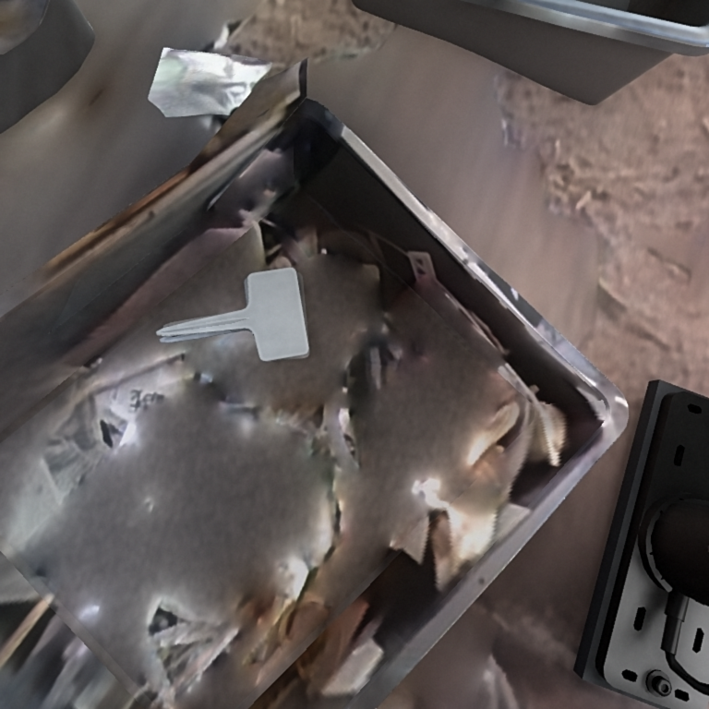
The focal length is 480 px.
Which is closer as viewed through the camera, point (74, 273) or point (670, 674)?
point (74, 273)

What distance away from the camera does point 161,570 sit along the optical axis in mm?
310

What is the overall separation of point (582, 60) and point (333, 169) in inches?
8.56

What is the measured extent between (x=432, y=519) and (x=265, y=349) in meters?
0.161

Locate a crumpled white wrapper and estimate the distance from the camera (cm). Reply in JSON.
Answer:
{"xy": [186, 72], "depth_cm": 34.3}

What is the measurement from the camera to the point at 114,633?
0.303 meters

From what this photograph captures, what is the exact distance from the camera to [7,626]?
0.896ft

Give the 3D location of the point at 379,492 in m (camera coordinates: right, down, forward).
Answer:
(0.017, 0.094, 0.324)

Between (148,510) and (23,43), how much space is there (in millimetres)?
346

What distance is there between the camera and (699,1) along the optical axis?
0.326 m

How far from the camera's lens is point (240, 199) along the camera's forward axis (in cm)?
32.0

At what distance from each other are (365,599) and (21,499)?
0.232m

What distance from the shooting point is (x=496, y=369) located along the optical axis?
0.340m

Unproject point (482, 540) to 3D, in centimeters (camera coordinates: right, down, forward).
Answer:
(7.5, 10.9, 28.1)

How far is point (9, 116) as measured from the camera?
14.84 inches

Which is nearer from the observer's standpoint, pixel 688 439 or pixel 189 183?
pixel 189 183

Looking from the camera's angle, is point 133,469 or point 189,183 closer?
point 189,183

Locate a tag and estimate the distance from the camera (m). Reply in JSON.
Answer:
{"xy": [286, 333], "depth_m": 0.329}

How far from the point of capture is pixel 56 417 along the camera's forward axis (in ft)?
1.049
